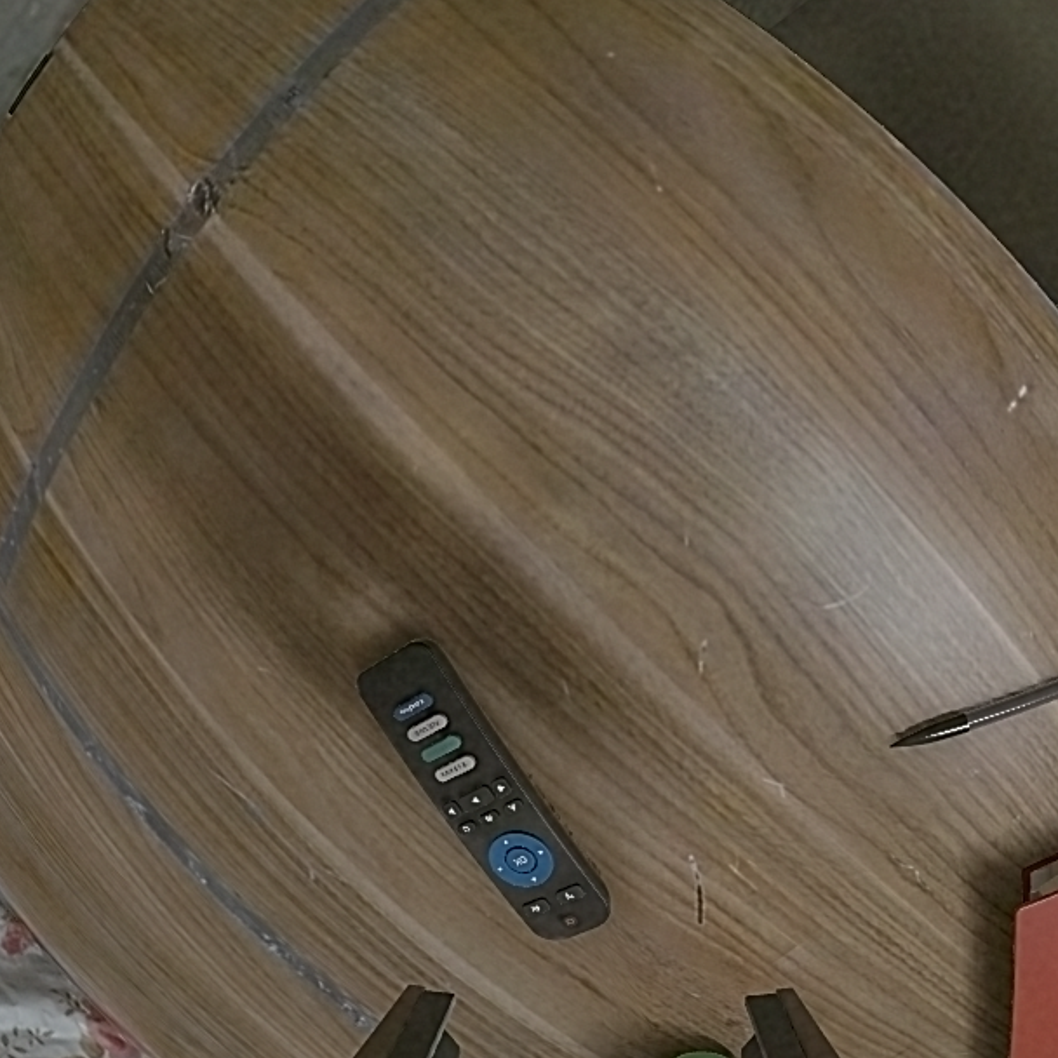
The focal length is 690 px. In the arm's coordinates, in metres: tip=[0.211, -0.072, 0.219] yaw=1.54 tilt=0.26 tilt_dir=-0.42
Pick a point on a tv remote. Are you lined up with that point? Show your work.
Tv remote: pixel (479, 764)
Spot straight below the gripper: (636, 797)
Offset right in the picture ≈ -0.059 m
Offset up in the picture ≈ 0.019 m
Picture right, in the arm's axes = (cos(yaw), sin(yaw)) = (cos(1.54), sin(1.54)) = (0.031, 1.000)
Picture up, in the arm's axes = (-sin(yaw), cos(yaw)) = (-1.000, 0.031)
Move = offset right * picture right + offset up * picture up = -0.059 * (0.031, 1.000) + 0.019 * (-1.000, 0.031) = (-0.021, -0.058) m
Goal = tip + move = (0.211, -0.072) + (-0.021, -0.058) = (0.190, -0.130) m
Length of the move = sqrt((-0.021)^2 + (-0.058)^2) = 0.062 m
Lined up (within 0.02 m)? 0.062 >= 0.02, so no
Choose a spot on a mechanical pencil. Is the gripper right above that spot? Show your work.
Mechanical pencil: pixel (1034, 702)
Spot straight below the gripper: (636, 797)
Offset right in the picture ≈ 0.160 m
Offset up in the picture ≈ 0.042 m
Picture right, in the arm's axes = (cos(yaw), sin(yaw)) = (cos(1.54), sin(1.54)) = (0.031, 1.000)
Picture up, in the arm's axes = (-sin(yaw), cos(yaw)) = (-1.000, 0.031)
Move = offset right * picture right + offset up * picture up = 0.160 * (0.031, 1.000) + 0.042 * (-1.000, 0.031) = (-0.037, 0.161) m
Goal = tip + move = (0.211, -0.072) + (-0.037, 0.161) = (0.174, 0.089) m
Length of the move = sqrt((-0.037)^2 + 0.161^2) = 0.165 m
Lined up (within 0.02 m)? 0.165 >= 0.02, so no
